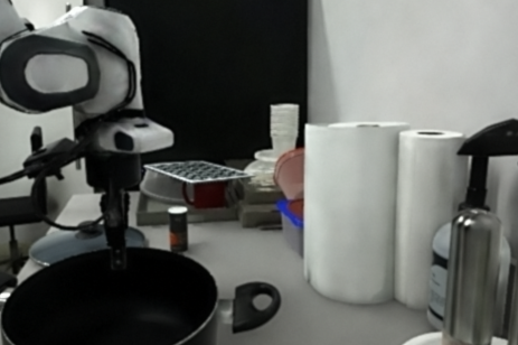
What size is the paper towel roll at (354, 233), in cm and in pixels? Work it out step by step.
Real size ~ 29.6 cm
Edges: (352, 302), (358, 122)
Apparent size = sqrt((358 - 352)**2 + (302 - 122)**2) = 180 px
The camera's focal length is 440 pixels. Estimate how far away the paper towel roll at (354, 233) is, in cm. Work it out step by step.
Depth = focal length * real size / apparent size = 440 * 29.6 / 180 = 72.4 cm
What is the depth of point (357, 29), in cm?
113.7
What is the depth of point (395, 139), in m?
0.716
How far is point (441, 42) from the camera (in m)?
0.799
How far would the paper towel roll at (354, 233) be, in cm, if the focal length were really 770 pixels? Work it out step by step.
Depth = focal length * real size / apparent size = 770 * 29.6 / 180 = 126.6 cm
